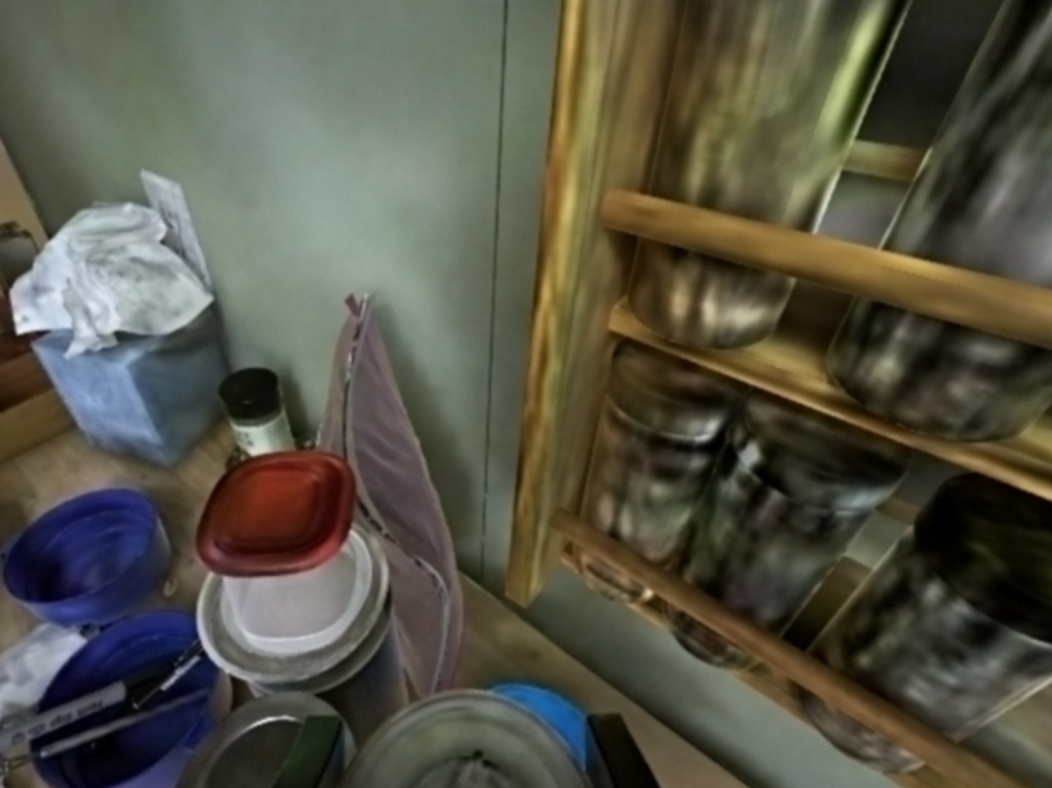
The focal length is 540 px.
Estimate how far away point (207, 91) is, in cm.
38.3
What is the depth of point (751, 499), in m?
0.16
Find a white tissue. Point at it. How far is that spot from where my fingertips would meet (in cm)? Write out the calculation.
Where the fingertips would meet: pixel (465, 755), depth ≈ 11.0 cm
White tissue: pixel (93, 279), depth ≈ 42.9 cm
Forward = object depth - fingertip depth = 42.9 - 11.0 = 31.9 cm
Right of the fingertips ≈ -29.3 cm
Down from the fingertips ≈ -15.3 cm
Straight-line distance = √(forward² + right² + down²) = √(31.9² + (-29.3)² + (-15.3)²) = 45.9 cm
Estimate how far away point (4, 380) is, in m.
0.61
